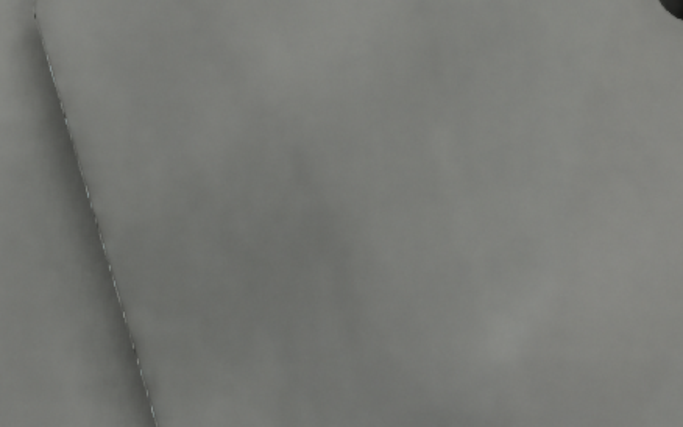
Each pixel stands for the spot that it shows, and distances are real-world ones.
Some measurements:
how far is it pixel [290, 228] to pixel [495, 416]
3.2cm.
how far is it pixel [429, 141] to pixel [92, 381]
5.4cm.
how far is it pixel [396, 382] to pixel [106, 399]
4.0cm.
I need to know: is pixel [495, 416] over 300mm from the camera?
No.
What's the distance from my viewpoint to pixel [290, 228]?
12.5cm.
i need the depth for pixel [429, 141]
12.5cm.
